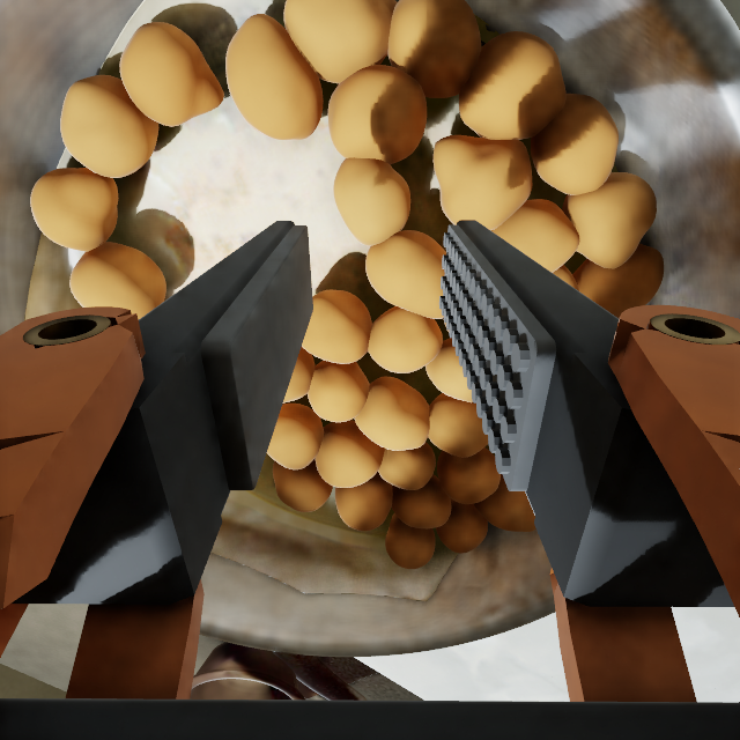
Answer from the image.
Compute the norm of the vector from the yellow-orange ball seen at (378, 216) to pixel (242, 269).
Approx. 84 millimeters.

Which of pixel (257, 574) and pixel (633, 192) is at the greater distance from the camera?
Pixel (257, 574).

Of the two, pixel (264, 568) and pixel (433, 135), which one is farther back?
Pixel (264, 568).

